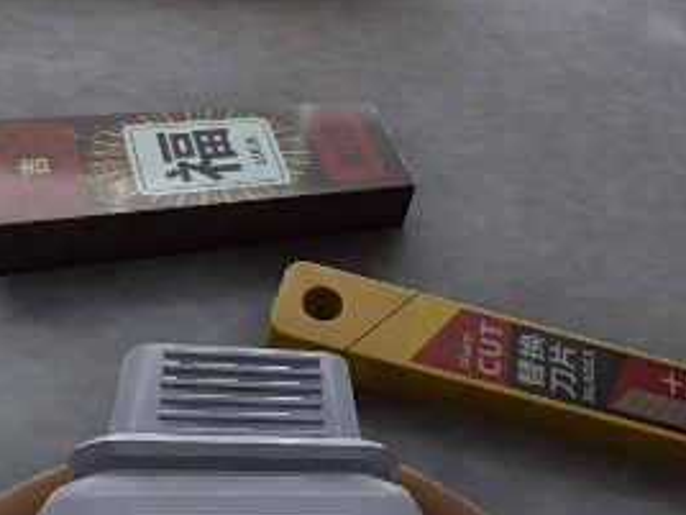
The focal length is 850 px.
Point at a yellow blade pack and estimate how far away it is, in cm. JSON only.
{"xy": [515, 359], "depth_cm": 12.6}
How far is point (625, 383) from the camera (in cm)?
12.8
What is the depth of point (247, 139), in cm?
14.1
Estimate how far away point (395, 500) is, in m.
0.07
